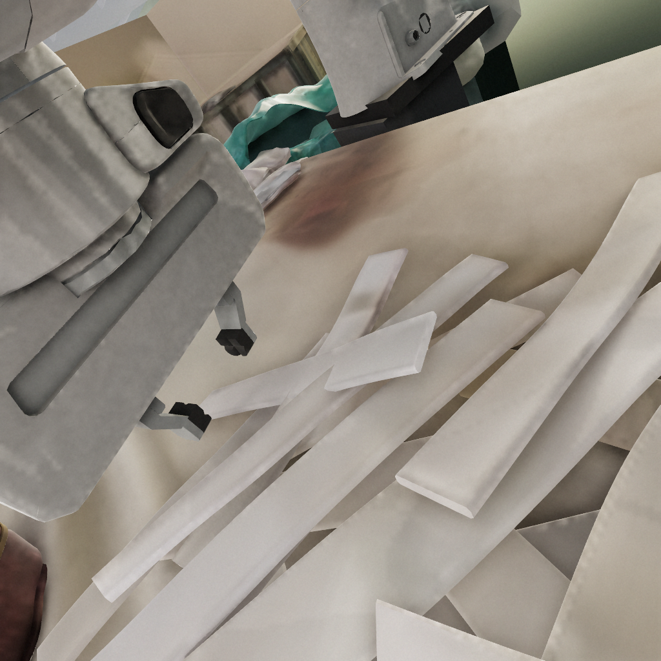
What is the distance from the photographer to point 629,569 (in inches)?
3.03

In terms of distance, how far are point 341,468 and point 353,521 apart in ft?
0.06

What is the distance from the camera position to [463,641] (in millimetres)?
73

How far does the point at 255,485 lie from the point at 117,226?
0.391 feet

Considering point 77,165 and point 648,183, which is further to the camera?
point 648,183

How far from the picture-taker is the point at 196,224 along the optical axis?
0.22 m

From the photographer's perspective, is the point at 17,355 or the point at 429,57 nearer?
the point at 17,355

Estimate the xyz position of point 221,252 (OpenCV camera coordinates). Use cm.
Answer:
(-6.3, -4.4, 23.3)

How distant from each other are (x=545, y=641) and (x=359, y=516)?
0.05 m

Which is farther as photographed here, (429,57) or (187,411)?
(429,57)

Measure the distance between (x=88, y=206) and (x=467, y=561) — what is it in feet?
0.53

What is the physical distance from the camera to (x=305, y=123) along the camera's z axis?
1311mm

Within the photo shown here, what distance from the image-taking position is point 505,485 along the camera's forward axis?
4.02 inches

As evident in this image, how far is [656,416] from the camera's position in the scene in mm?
94

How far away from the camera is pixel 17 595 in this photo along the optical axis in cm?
23.5

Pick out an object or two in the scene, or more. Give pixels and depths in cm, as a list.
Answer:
- white strip (270, 388): 22.4 cm

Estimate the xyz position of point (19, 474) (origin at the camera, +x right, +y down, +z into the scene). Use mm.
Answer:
(-113, 52, 148)

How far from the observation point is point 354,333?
0.21m
